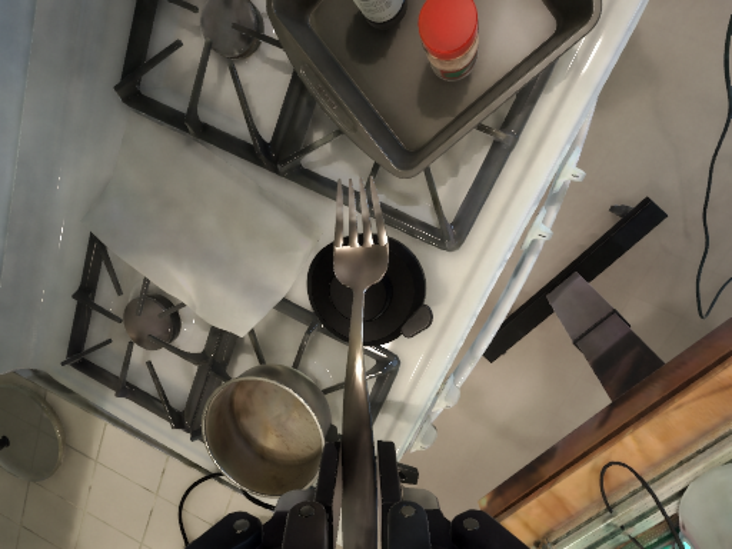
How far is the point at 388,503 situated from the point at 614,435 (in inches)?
23.33

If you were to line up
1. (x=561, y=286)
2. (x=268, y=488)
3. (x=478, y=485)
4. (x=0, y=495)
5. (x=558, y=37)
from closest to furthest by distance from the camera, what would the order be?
1. (x=558, y=37)
2. (x=268, y=488)
3. (x=0, y=495)
4. (x=561, y=286)
5. (x=478, y=485)

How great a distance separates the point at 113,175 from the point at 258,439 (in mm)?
399

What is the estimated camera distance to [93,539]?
2.430 feet

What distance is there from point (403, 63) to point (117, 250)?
0.418m

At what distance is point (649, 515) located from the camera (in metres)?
0.544

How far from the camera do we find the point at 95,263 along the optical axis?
24.48 inches

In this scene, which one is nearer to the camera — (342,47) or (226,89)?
(342,47)

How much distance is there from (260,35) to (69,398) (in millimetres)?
606

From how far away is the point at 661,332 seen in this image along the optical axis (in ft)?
4.348

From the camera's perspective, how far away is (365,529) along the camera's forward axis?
17.5 centimetres

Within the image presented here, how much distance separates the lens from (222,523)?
13.0 centimetres

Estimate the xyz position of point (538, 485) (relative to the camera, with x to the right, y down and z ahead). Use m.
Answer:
(0.254, 0.311, 0.652)

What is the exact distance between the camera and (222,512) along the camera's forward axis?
66.2 centimetres

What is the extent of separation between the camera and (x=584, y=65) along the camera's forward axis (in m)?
0.425

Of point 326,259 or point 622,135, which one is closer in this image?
point 326,259

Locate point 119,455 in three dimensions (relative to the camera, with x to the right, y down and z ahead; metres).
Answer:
(-0.381, 0.279, 0.682)
